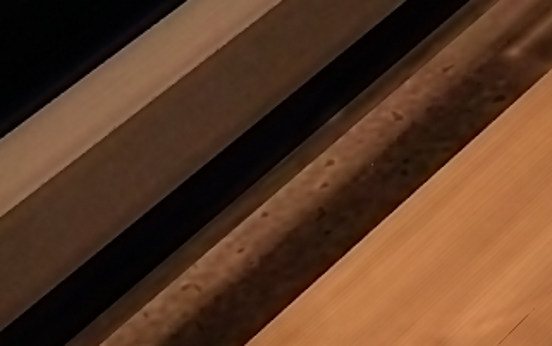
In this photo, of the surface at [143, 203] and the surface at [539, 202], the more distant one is the surface at [143, 203].
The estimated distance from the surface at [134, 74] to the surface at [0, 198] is 19.1 cm.
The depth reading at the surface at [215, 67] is 109.9 cm.
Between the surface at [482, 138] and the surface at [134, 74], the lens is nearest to the surface at [482, 138].
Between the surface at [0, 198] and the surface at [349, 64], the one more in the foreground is the surface at [0, 198].
